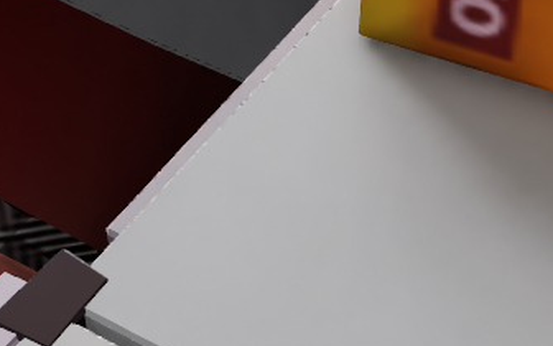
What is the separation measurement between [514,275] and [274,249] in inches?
2.85

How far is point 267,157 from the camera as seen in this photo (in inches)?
30.02

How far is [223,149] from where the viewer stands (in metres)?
0.77

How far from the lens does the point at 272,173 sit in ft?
2.48

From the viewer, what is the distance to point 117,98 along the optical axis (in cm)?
186.5

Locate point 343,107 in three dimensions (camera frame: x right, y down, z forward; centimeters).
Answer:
(2.1, -2.1, 77.6)

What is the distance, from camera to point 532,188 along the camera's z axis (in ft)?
2.46

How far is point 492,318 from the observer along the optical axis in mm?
715

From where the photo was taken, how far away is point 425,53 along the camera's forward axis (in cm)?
79.0

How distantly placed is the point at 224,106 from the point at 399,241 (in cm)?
8.6

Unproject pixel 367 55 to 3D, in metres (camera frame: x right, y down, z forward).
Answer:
(0.030, -0.038, 0.792)

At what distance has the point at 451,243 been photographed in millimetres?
735

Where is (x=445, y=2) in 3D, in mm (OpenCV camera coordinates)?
(53, -54, 770)

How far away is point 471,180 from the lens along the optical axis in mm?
752
